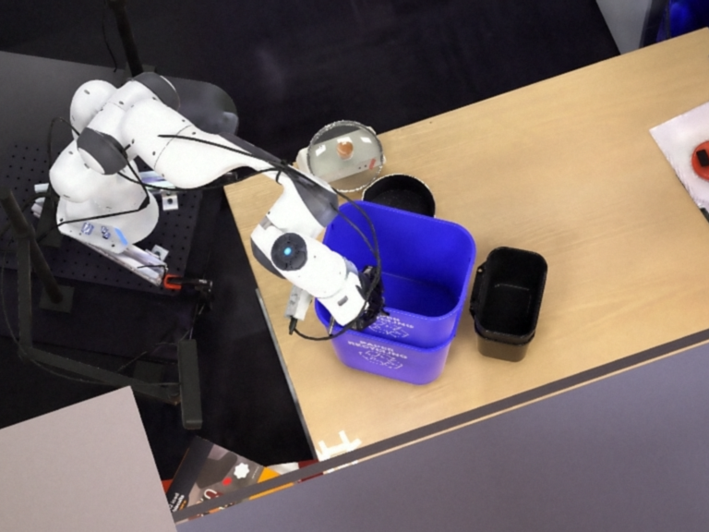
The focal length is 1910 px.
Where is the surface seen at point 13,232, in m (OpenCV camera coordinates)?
(-0.681, -0.067, 3.806)

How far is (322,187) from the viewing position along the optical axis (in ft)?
11.116

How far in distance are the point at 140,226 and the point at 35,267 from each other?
0.901ft

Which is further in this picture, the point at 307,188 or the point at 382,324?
the point at 382,324

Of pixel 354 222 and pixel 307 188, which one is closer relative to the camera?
pixel 307 188

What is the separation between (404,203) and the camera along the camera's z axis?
166.37 inches

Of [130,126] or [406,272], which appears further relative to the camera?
[406,272]

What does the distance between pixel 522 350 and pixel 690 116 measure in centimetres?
70.9

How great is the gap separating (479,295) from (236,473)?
2.262ft

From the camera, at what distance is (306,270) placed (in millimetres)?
3315

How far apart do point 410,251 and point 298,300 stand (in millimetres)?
395

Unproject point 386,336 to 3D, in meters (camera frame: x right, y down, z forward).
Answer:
(0.063, 0.140, 3.798)

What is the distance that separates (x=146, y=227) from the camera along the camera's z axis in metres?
4.160

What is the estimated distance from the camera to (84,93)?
11.832ft

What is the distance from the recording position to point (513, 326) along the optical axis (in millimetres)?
4066

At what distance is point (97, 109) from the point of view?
359.3cm

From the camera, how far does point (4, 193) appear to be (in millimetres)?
3640
